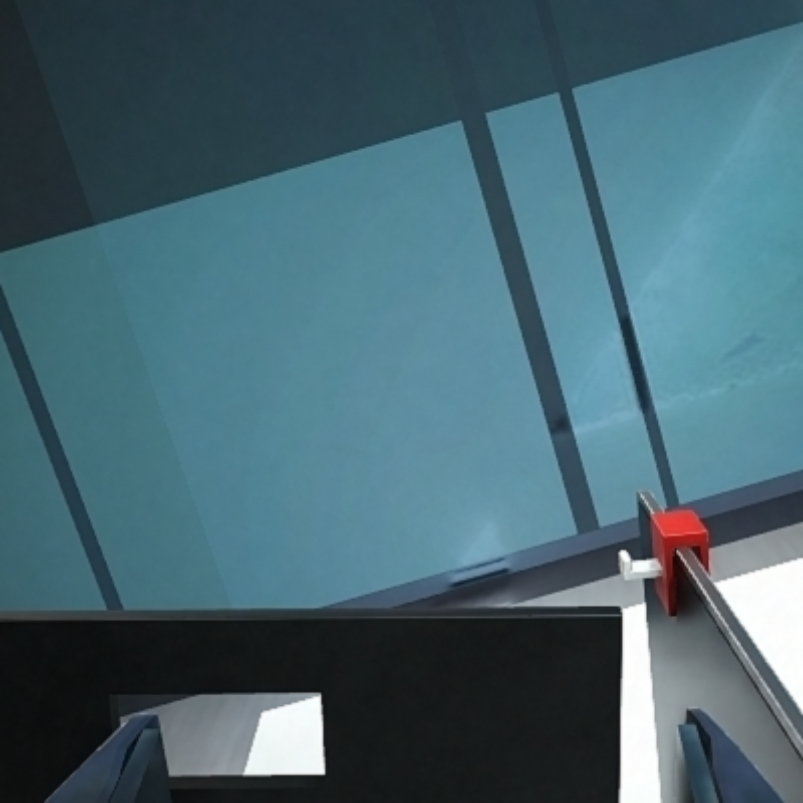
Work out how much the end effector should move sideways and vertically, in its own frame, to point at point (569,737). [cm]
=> It's 1.5 cm right and 2.8 cm down in the gripper's frame.
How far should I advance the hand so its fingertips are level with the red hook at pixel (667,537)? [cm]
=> 25.6 cm more.
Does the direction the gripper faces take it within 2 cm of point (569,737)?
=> nope
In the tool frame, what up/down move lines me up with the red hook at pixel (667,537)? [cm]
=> Go 14.7 cm down.
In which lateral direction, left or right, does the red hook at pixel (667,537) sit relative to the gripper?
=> Right for the red hook at pixel (667,537).
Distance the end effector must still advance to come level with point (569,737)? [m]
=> Something like 0.035 m.
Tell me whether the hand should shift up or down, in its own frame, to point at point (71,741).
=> For pointing at point (71,741), the required vertical shift in the end effector's frame is down.
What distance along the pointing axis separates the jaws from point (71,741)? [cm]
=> 3.5 cm in the pointing direction.
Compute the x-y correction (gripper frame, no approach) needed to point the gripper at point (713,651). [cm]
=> In the gripper frame, pointing the fingers straight at point (713,651) calls for a shift of 6.9 cm right and 15.2 cm down.
